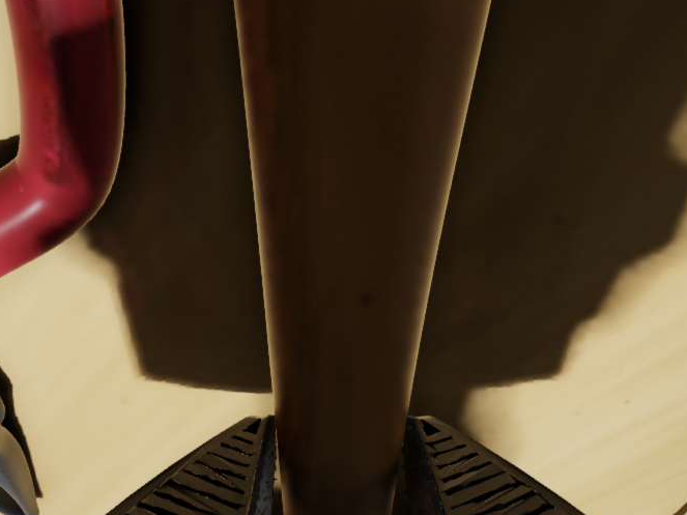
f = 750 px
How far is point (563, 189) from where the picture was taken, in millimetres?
117 mm.
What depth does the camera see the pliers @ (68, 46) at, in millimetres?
84 mm.
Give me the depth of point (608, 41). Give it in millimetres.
100 mm.
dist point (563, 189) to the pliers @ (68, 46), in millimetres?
74 mm.
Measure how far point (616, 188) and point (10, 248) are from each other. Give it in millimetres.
89 mm.
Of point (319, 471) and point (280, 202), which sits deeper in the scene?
Point (319, 471).
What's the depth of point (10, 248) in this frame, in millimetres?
101 mm.
